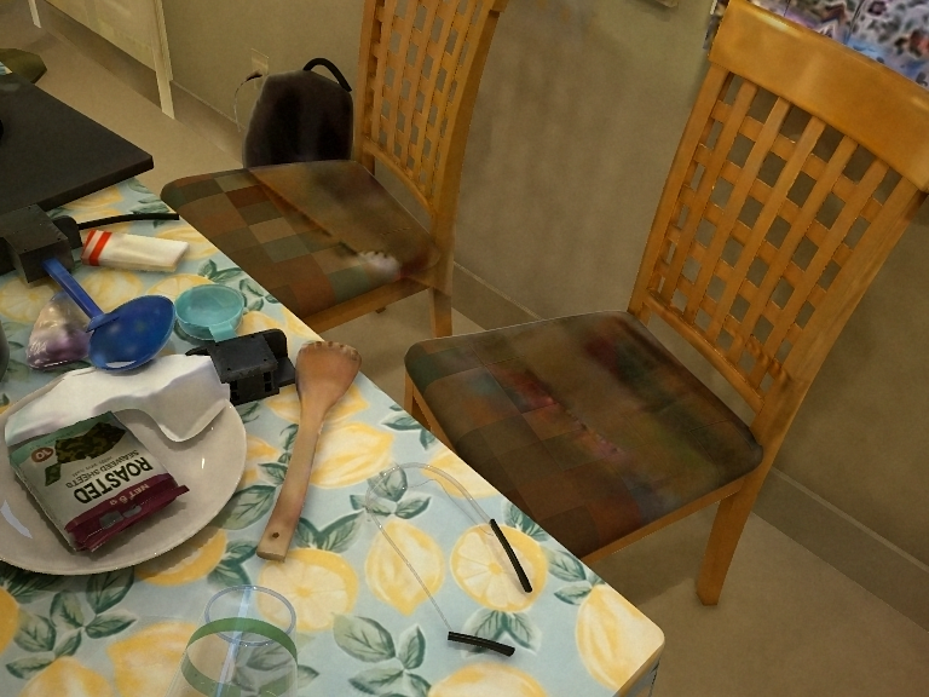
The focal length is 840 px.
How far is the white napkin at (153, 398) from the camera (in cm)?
70.9
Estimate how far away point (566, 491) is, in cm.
112.8
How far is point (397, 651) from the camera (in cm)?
61.5
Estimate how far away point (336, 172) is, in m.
1.706
